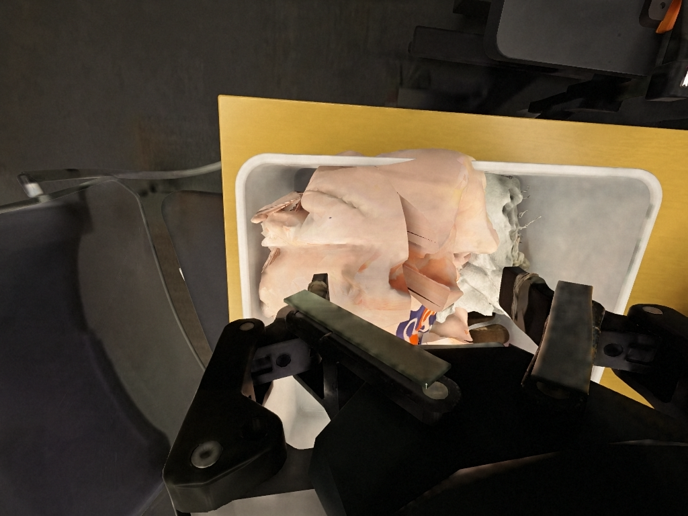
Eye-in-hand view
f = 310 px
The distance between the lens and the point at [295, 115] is 0.342 metres.
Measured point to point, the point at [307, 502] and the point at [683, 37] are 0.498 metres apart.
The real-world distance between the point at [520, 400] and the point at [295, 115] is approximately 0.341 metres.
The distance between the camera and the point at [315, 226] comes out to 0.181 metres.
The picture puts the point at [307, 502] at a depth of 0.065 metres.
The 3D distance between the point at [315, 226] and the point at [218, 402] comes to 0.119 metres.
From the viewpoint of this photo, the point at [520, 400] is 0.072 metres away.
